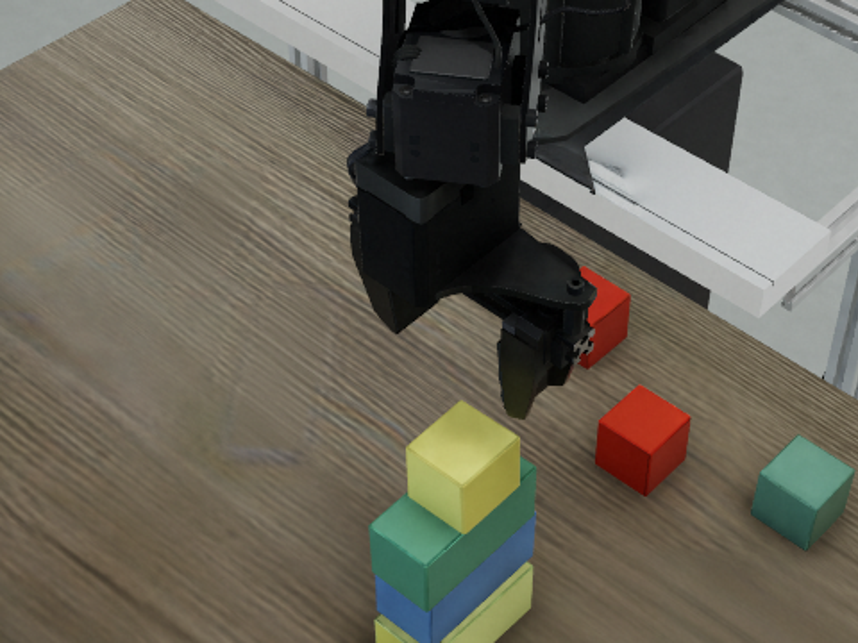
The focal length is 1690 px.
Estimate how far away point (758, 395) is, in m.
0.778
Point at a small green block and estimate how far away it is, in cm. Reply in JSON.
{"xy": [783, 501], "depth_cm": 70.6}
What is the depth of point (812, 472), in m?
0.708
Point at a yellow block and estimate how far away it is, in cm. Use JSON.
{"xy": [490, 611], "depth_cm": 65.8}
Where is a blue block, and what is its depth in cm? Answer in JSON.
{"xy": [433, 624], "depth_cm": 62.7}
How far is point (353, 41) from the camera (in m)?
0.968
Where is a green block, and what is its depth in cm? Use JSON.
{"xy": [424, 538], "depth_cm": 60.4}
